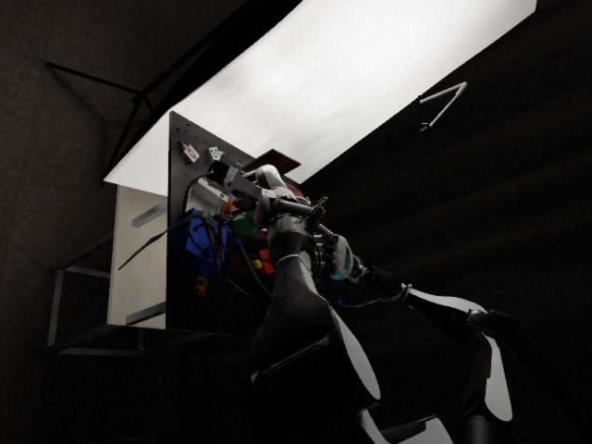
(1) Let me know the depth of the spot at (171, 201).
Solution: 32.8 in
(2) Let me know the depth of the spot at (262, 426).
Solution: 11.4 in
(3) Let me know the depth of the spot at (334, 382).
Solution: 11.0 in
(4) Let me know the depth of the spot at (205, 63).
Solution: 45.3 in
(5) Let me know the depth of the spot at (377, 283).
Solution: 39.2 in
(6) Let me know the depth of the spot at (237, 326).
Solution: 33.8 in
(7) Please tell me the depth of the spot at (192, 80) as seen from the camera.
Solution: 44.7 in
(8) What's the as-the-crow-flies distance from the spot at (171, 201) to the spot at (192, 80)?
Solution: 18.5 in
